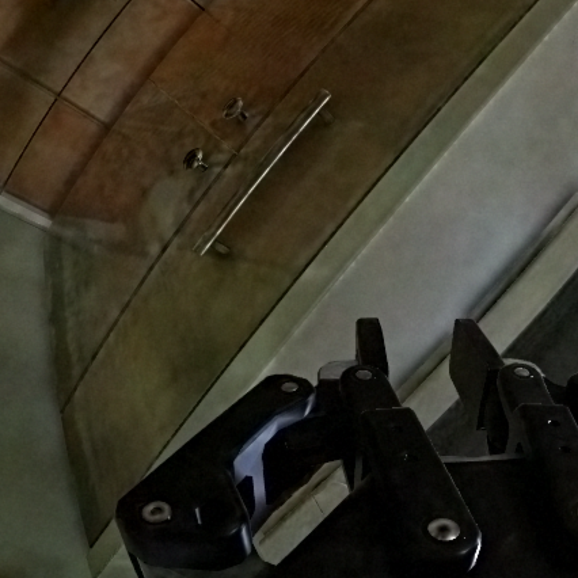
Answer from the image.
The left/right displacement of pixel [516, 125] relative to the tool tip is 0.124 m right.
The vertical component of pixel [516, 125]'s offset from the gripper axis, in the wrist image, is 0.081 m up.
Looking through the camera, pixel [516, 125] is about 0.355 m away.
